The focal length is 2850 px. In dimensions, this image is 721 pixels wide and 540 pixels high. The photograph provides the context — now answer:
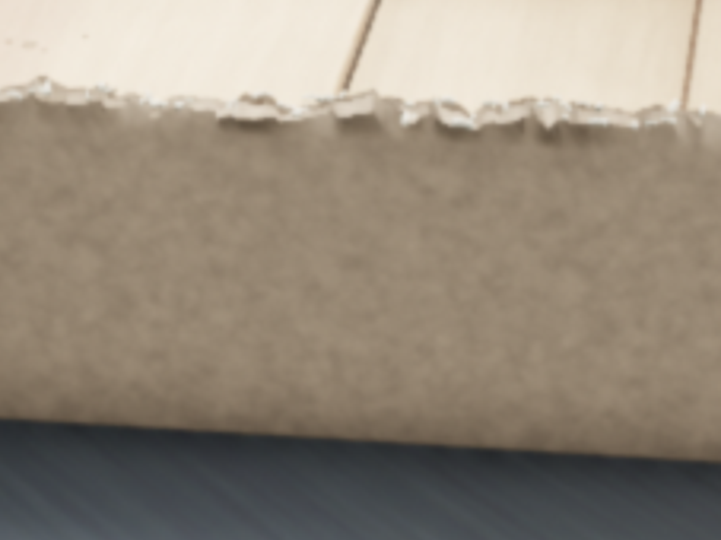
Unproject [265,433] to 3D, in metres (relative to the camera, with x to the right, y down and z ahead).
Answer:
(-0.013, 0.022, 0.385)

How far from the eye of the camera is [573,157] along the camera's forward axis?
0.357 metres

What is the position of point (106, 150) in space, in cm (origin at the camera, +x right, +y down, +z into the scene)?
(-3.3, -1.5, 36.6)

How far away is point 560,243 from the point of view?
14.30 inches

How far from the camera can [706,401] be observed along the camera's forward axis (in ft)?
1.221

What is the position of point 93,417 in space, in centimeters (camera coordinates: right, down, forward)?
(-3.6, 2.0, 38.8)

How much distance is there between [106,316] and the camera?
37.9 cm

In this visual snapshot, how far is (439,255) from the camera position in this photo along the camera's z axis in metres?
0.367

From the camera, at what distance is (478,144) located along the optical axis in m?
0.358

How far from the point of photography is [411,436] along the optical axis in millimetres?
382

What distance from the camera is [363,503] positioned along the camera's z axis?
37.1cm

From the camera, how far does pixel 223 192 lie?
367mm
